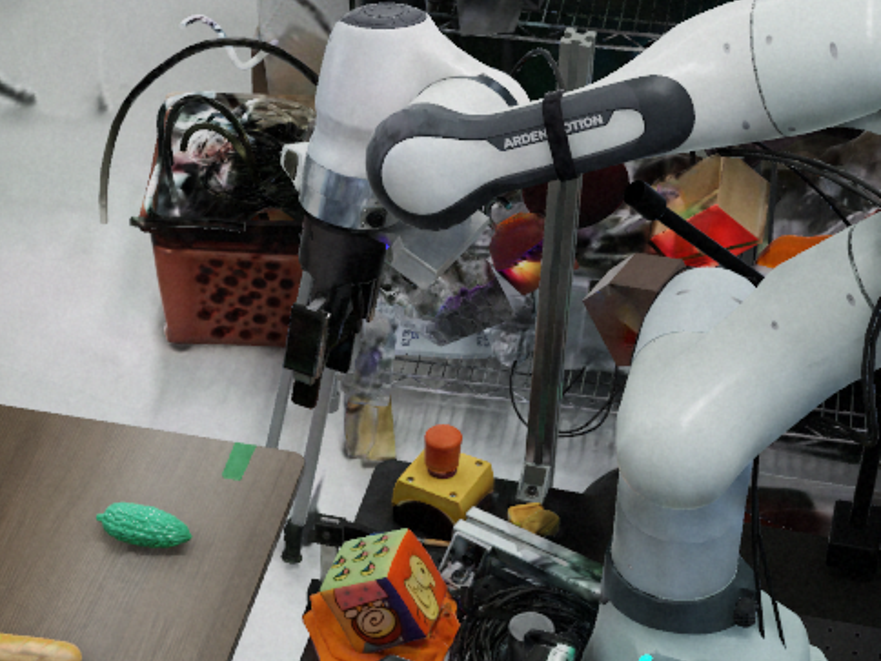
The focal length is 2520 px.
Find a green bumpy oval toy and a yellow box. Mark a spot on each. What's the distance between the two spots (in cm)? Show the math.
Green bumpy oval toy: pixel (155, 525), depth: about 254.8 cm
Yellow box: pixel (448, 472), depth: about 251.1 cm
Difference across the image: about 29.9 cm
Depth difference = 254.8 - 251.1 = 3.7 cm
Total distance = sqrt(difference across the image^2 + depth difference^2) = sqrt(29.9^2 + 3.7^2) = 30.1 cm
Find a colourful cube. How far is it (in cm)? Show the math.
Location: (401, 581)
Edges: (353, 539), (413, 640)
Size in pixels = sqrt((413 - 353)^2 + (640 - 539)^2) = 117 px
Physical size: about 11.6 cm
Distance from the camera = focal length * physical size / size in pixels = 2520 * 11.6 / 117 = 249.8 cm
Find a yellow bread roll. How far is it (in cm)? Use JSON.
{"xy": [53, 658], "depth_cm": 242.3}
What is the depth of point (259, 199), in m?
3.77
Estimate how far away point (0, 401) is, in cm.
383.1
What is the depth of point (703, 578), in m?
2.16
